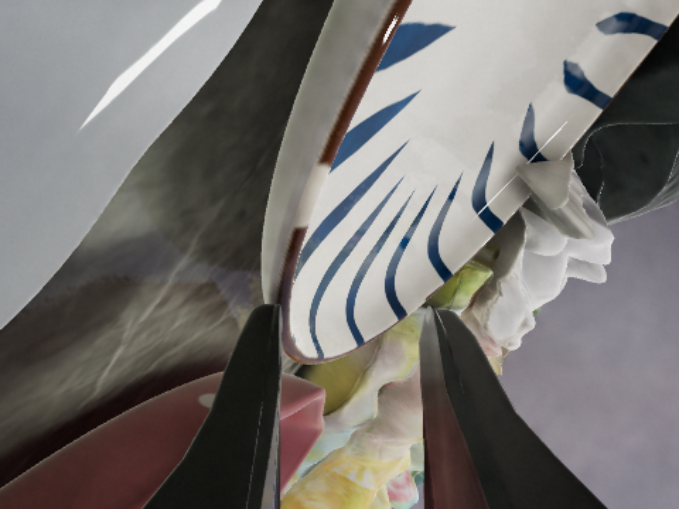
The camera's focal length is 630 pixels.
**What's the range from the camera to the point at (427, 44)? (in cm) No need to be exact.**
11 cm

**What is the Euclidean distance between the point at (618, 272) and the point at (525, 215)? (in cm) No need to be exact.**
36 cm

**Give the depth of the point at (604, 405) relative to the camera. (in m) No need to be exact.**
0.60 m

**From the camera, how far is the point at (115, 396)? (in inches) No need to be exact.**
5 in

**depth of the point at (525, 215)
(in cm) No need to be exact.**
26 cm

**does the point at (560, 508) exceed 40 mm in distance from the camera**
Yes

